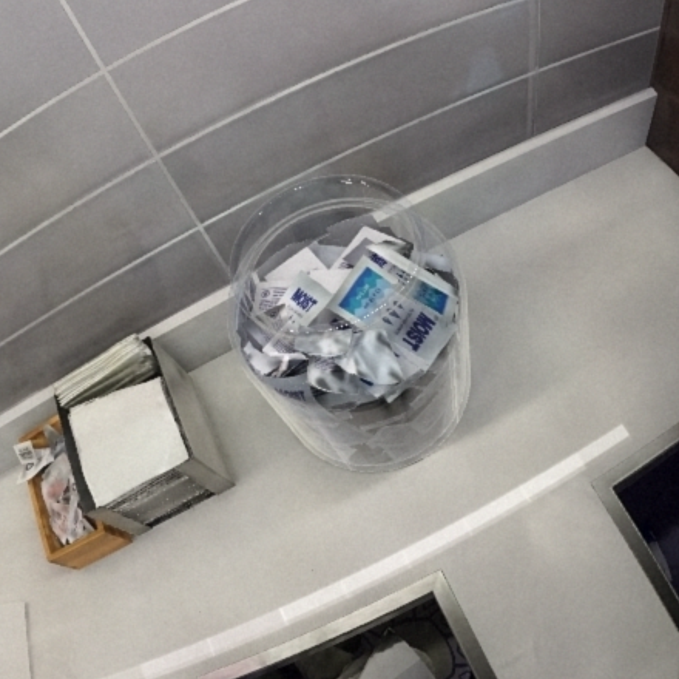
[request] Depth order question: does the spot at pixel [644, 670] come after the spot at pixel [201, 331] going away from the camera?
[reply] No
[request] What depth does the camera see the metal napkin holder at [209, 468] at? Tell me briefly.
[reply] It's roughly 0.584 meters from the lens.
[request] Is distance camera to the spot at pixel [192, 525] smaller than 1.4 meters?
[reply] Yes
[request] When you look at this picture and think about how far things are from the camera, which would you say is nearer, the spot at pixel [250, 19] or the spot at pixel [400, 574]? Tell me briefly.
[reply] It looks like the spot at pixel [250, 19] is nearer.
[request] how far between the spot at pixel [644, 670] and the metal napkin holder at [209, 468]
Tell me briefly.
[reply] ~0.492 meters
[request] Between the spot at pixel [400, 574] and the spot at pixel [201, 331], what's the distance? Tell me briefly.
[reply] Somewhere around 0.357 meters.
